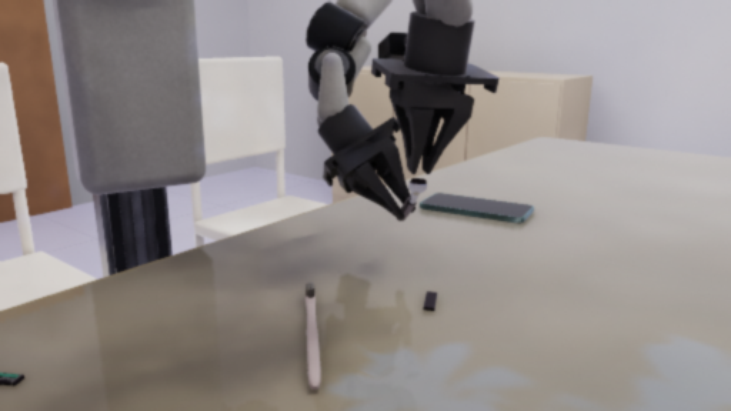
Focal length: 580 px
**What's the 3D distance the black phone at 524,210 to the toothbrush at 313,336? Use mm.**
492 millimetres

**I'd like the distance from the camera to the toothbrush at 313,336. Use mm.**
509 millimetres or so.

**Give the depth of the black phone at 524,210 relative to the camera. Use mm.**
890 millimetres from the camera.

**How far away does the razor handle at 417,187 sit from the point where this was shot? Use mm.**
The razor handle at 417,187 sits about 615 millimetres away.

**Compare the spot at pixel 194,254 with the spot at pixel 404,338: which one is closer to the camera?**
The spot at pixel 404,338 is the nearer one.

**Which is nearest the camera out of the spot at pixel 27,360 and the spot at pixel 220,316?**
The spot at pixel 27,360.

